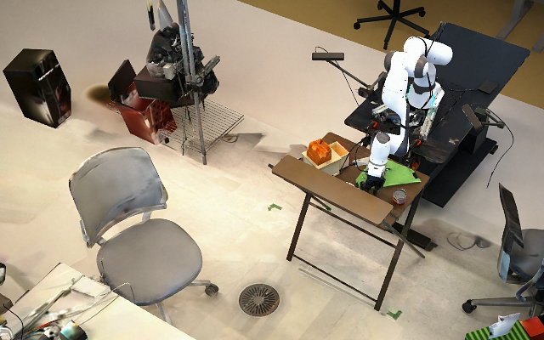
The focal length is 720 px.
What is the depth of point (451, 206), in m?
4.565
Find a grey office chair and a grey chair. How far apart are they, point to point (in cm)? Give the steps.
Grey office chair: at (516, 246), depth ≈ 364.4 cm
Grey chair: at (172, 250), depth ≈ 372.8 cm
Gap across the image ≈ 174.7 cm
Depth gap = 372.8 − 364.4 = 8.4 cm
Straight-line distance = √(gap across the image² + depth gap²) = √(174.7² + 8.4²) = 174.9 cm
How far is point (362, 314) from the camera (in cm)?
399.1
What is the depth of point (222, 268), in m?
4.254
